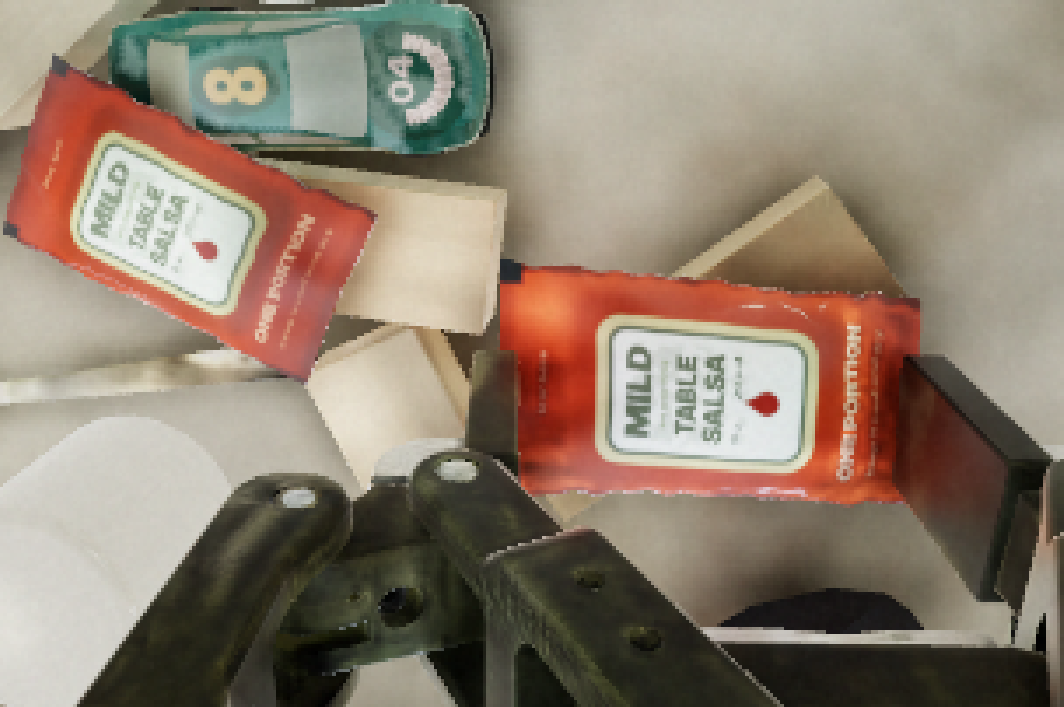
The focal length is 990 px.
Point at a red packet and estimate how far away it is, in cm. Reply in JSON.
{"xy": [736, 383], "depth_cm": 15.5}
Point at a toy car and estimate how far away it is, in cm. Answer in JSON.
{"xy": [253, 92], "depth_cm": 17.3}
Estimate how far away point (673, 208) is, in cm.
18.5
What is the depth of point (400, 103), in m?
0.175
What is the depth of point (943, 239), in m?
0.178
